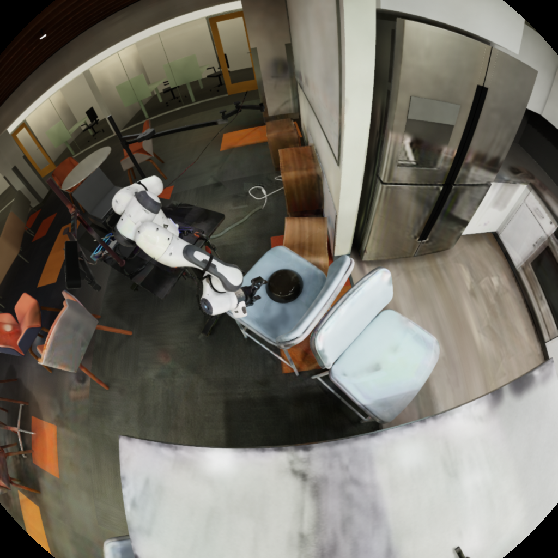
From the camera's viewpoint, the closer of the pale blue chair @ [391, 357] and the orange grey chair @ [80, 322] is the pale blue chair.
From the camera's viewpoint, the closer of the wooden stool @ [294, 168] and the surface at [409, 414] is the surface at [409, 414].
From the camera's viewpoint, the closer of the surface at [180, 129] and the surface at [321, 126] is the surface at [180, 129].
